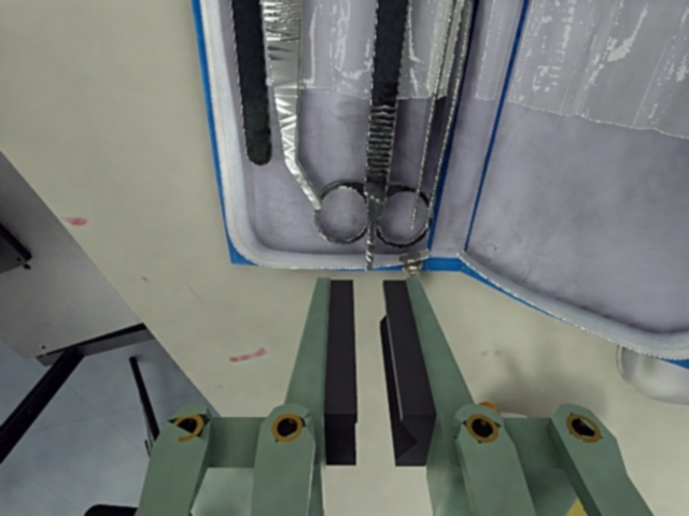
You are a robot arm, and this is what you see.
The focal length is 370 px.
what sideways move puts the gripper in line with point (472, 62)?
Answer:
Best guess: 3.2 cm right.
what sideways move puts the gripper in line with the scissors @ (343, 240)?
Answer:
Best guess: 0.8 cm left.
what sideways move puts the gripper in line with the straight tweezers @ (454, 75)?
Answer:
Best guess: 2.6 cm right.
what sideways move puts the gripper in line with the curved tweezers @ (287, 25)?
Answer:
Best guess: 2.4 cm left.
